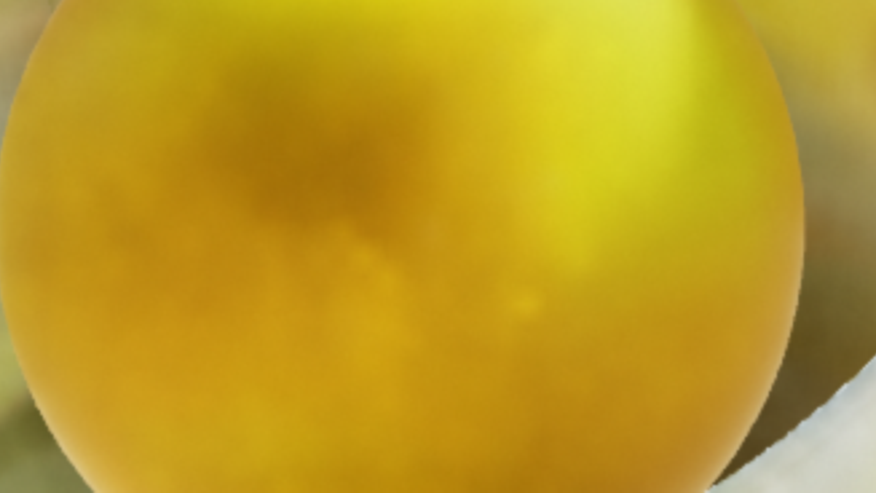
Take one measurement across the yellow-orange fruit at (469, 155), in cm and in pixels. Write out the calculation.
Real size ≈ 6.1 cm
Edge pixels: (0, 155), (798, 155)
Size in pixels = 798 - 0 = 798 px
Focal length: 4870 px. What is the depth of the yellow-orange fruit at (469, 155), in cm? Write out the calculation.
Depth = focal length * real size / size in pixels = 4870 * 6.1 / 798 = 37.2 cm
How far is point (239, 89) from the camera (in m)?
0.356
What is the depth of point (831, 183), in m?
0.404
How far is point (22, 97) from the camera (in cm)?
37.6
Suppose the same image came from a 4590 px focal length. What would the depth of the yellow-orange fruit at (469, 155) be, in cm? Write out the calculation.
Depth = focal length * real size / size in pixels = 4590 * 6.1 / 798 = 35.1 cm
